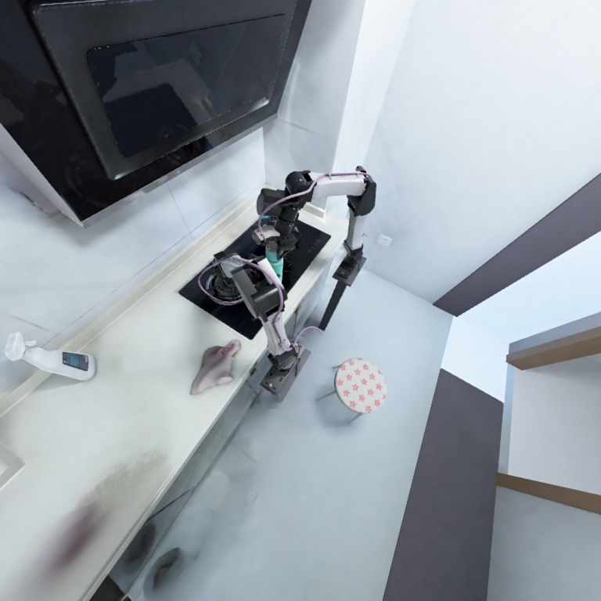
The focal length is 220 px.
Judge whether the crumpled cloth @ column 219, row 357 lies more than 150 cm away from the camera. Answer: nope
depth of the white spray bottle @ column 46, row 358 Answer: roughly 62 cm
The floral stool @ column 356, row 376 is how far from the camera? Answer: roughly 120 cm
Pick the nearer of the point at column 47, row 464 and the point at column 264, row 517. Answer: the point at column 47, row 464
What distance separates the point at column 397, row 384 from the camera? Answer: roughly 163 cm
How much more distant from the viewpoint is the point at column 223, row 429 than the point at column 7, row 293? Answer: roughly 47 cm
In terms of distance to the camera, which is greater: the point at column 10, row 279 or the point at column 444, row 553? Answer: the point at column 444, row 553
